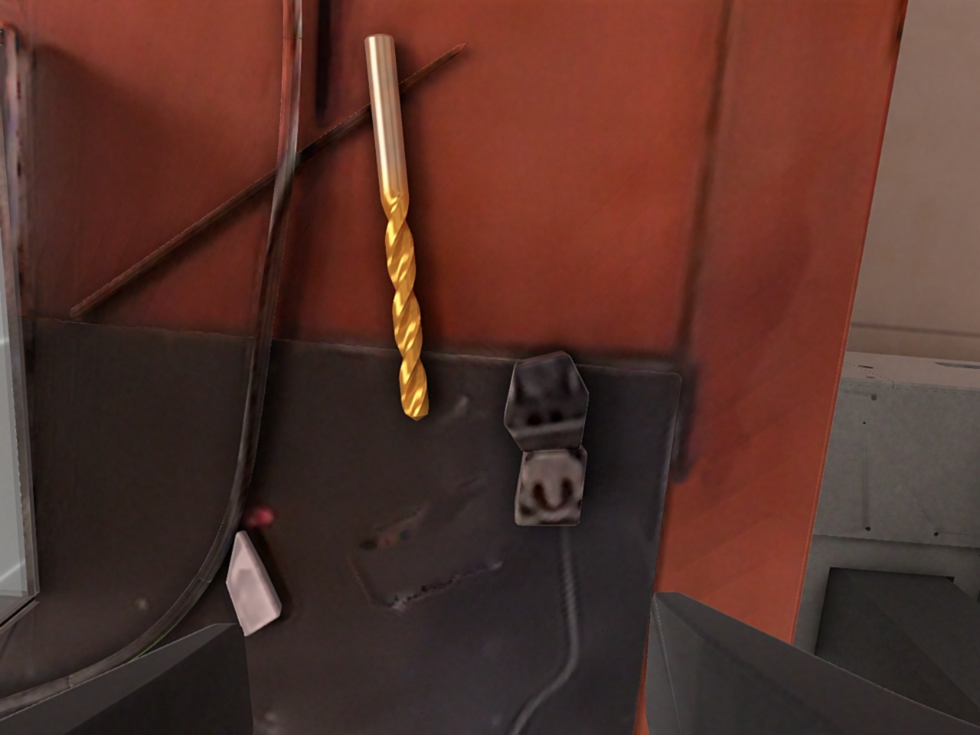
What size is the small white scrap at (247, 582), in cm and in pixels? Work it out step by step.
Real span ≈ 2.4 cm
Endpoints: (233, 546), (264, 624)
Span in pixels = sqrt((264 - 233)^2 + (624 - 546)^2) = 84 px
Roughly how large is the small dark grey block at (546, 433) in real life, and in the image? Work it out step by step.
Real span ≈ 4.4 cm
Endpoints: (546, 353), (546, 525)
Span in pixels = 525 - 353 = 172 px
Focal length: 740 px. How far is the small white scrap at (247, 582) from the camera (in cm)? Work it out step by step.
Depth = focal length * real span / span in pixels = 740 * 2.4 / 84 = 21.1 cm
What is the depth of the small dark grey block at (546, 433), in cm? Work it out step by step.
Depth = focal length * real span / span in pixels = 740 * 4.4 / 172 = 18.9 cm
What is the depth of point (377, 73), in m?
0.174
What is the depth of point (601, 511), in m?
0.201
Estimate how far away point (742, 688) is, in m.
0.049
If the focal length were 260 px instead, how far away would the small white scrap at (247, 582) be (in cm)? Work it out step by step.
Depth = focal length * real span / span in pixels = 260 * 2.4 / 84 = 7.4 cm
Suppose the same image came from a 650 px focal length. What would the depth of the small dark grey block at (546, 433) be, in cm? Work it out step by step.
Depth = focal length * real span / span in pixels = 650 * 4.4 / 172 = 16.6 cm
